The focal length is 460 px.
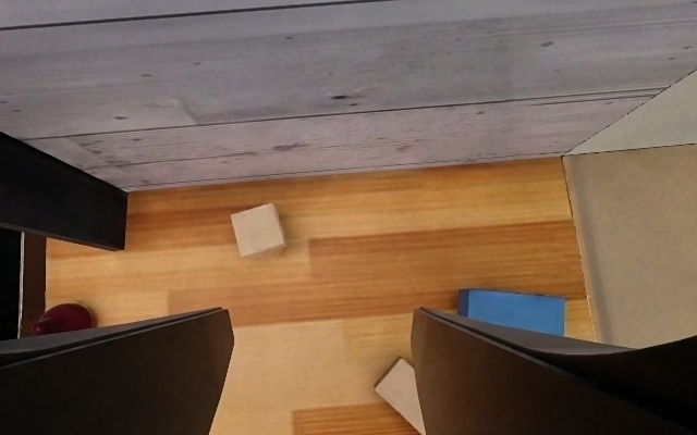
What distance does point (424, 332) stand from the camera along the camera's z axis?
92 millimetres

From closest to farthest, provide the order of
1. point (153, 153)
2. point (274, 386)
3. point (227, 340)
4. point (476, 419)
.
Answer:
point (476, 419), point (227, 340), point (153, 153), point (274, 386)

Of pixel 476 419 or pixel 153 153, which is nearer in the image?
pixel 476 419

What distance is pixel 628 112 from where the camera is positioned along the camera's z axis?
0.881 ft

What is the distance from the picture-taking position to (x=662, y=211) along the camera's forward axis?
344 mm

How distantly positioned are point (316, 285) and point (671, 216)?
0.874 feet

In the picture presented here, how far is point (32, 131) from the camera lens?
8.57 inches

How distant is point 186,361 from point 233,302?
0.259 metres

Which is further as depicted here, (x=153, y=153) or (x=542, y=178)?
(x=542, y=178)

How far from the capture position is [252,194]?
344mm

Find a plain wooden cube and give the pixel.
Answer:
(260, 232)

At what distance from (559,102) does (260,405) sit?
0.873 ft

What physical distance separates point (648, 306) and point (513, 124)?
0.589 ft

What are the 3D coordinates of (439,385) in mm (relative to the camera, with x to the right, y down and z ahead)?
(16, 29, 80)

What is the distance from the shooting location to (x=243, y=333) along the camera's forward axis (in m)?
0.328

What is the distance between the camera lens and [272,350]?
32.6cm

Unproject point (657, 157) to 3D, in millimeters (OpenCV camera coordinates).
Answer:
(233, -46, 351)

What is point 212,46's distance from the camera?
160 millimetres
